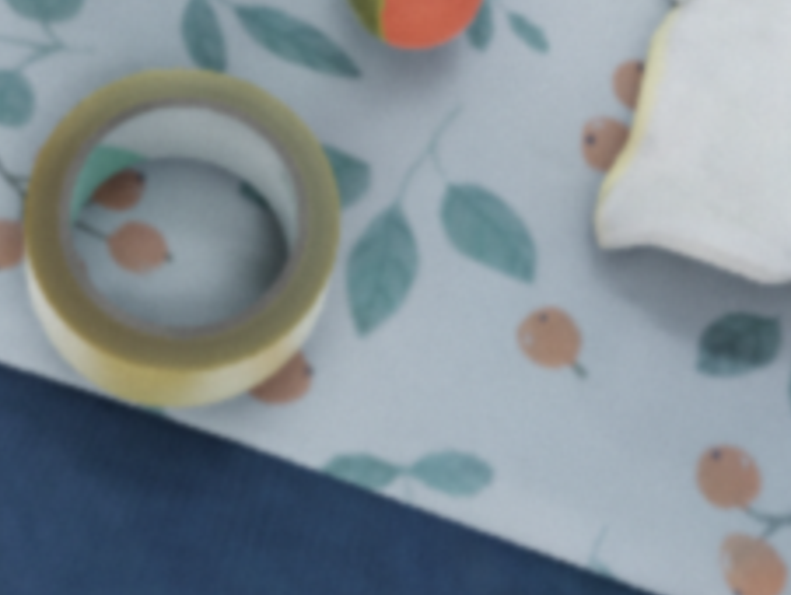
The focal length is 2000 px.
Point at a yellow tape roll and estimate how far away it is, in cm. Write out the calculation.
Pixel: (82, 141)
Opposite edges: (182, 66), (182, 406)
Size in pixels = 406 - 66 = 340 px
True size ≈ 11.0 cm
Depth = focal length * true size / size in pixels = 2000 * 11.0 / 340 = 64.7 cm
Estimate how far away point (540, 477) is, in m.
0.670
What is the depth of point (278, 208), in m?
0.682
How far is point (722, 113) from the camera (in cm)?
70.3
